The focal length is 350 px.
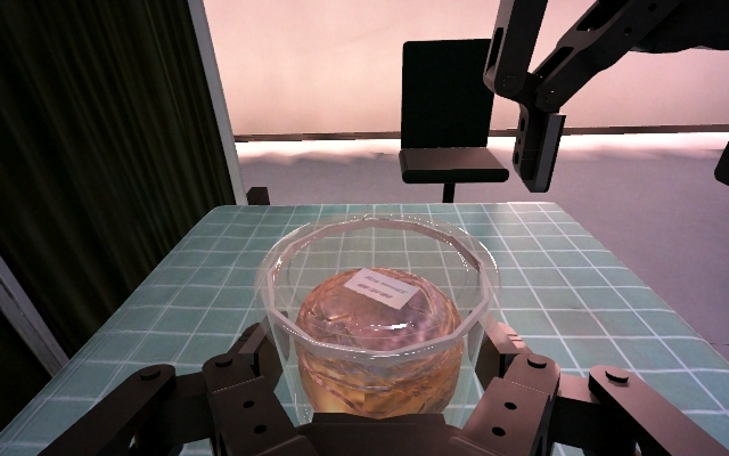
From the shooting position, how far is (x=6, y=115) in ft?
1.720

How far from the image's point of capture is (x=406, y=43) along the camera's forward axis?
146.9 centimetres

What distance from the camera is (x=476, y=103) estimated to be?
1.572m

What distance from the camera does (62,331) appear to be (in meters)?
0.623

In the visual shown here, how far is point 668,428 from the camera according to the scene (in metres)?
0.074

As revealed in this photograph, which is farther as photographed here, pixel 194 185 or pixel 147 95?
pixel 194 185

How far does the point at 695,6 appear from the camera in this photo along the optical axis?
124 millimetres

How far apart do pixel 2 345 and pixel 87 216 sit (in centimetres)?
24.3

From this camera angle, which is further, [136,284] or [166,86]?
[166,86]

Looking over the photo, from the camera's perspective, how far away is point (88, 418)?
0.262 feet

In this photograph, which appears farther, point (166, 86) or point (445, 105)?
point (445, 105)

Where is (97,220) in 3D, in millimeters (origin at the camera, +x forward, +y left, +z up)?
(683, 527, 15)

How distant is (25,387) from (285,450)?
0.769 meters

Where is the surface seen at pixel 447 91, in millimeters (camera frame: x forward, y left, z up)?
(1552, -370, 610)

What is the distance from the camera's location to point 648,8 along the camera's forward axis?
12.4cm

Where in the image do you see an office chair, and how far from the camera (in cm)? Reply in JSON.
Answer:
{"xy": [440, 84], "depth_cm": 153.9}

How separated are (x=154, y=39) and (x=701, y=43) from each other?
3.249 ft

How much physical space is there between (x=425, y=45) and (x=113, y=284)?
1.398 m
